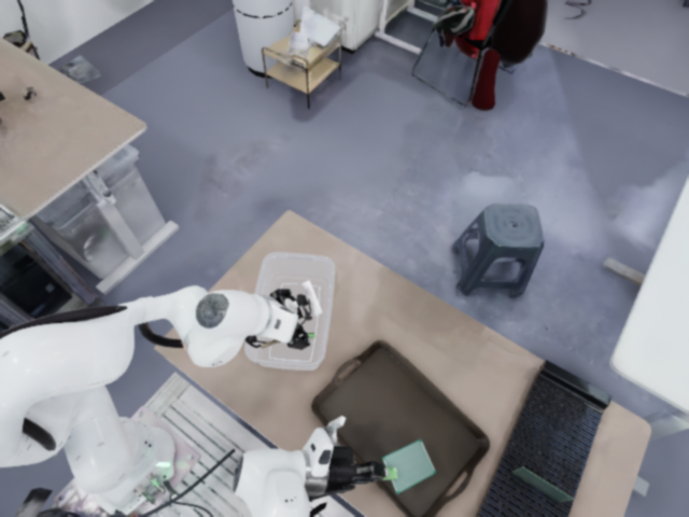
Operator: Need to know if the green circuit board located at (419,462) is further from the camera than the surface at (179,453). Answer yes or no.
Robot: No.
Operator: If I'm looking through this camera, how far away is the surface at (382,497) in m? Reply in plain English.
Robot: It's roughly 1.10 m from the lens.
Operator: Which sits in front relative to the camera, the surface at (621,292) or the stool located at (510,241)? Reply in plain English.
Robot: The stool located at (510,241) is the nearer one.
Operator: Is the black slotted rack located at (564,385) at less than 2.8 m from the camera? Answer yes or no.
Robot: Yes.
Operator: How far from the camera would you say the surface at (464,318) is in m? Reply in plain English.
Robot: The surface at (464,318) sits about 1.35 m away.
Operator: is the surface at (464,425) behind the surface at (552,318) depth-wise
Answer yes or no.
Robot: No.
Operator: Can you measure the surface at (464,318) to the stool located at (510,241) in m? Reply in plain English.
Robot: roughly 0.83 m
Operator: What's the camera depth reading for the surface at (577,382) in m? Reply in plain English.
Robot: Somewhere near 1.20 m.
